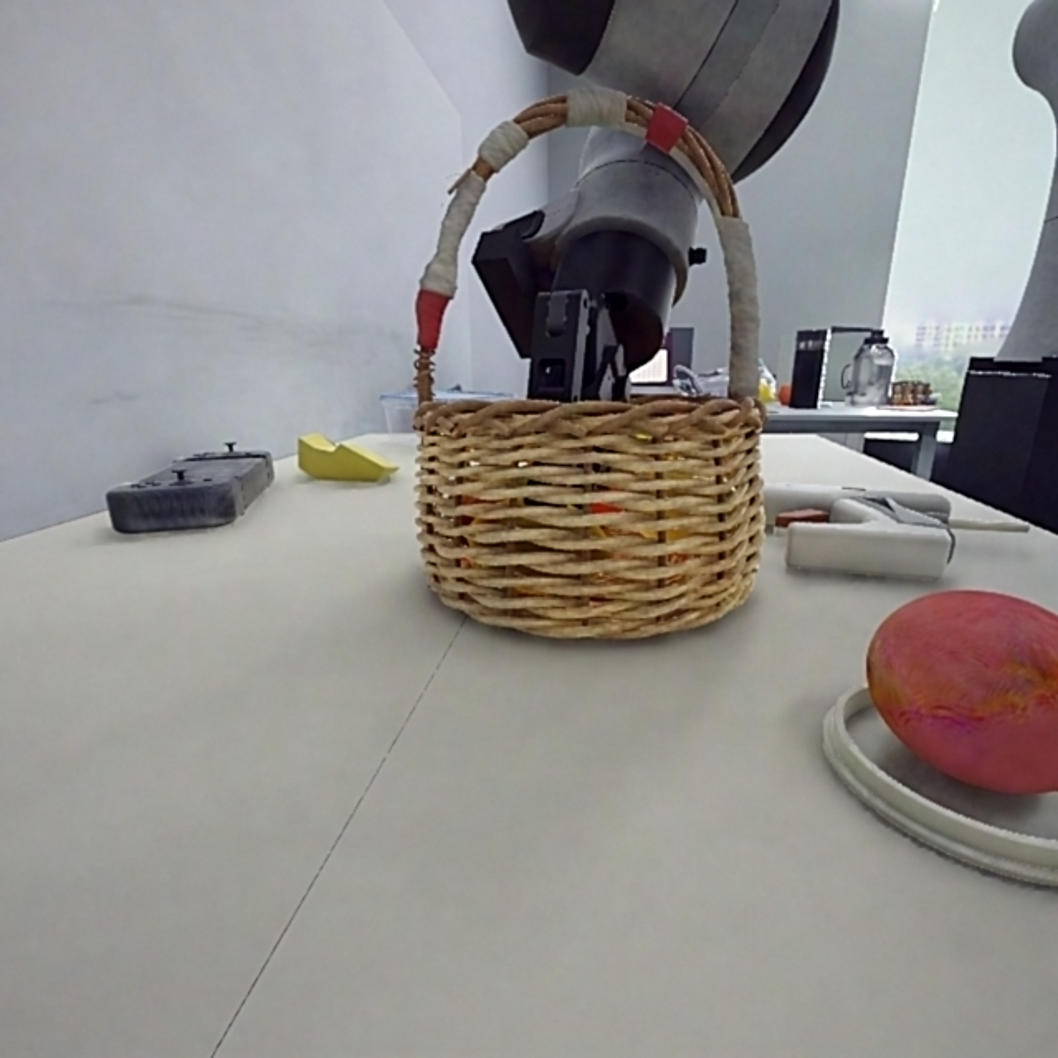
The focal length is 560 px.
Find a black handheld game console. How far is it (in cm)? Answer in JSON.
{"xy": [228, 493], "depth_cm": 46.9}
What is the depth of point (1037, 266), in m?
0.597
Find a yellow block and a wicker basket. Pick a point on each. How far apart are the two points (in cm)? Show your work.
Yellow block: at (314, 455), depth ≈ 63.6 cm
Wicker basket: at (718, 445), depth ≈ 26.9 cm
Difference in the image plane ≈ 33.4 cm
Depth difference = 63.6 - 26.9 = 36.7 cm
Distance = sqrt(difference in the image plane^2 + depth difference^2) = sqrt(33.4^2 + 36.7^2) = 49.6 cm
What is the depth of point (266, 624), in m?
0.296
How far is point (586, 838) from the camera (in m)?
0.161
